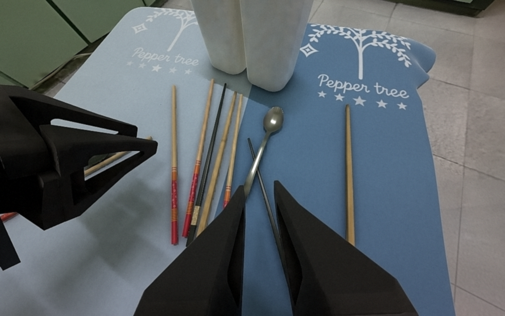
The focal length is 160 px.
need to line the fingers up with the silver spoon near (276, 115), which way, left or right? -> right
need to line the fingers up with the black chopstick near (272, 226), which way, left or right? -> right
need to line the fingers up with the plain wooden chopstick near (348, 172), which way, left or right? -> right
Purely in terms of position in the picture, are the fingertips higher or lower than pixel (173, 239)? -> higher
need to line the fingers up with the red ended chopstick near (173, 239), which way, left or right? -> left
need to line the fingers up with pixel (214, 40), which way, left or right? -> left
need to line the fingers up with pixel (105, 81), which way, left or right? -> left
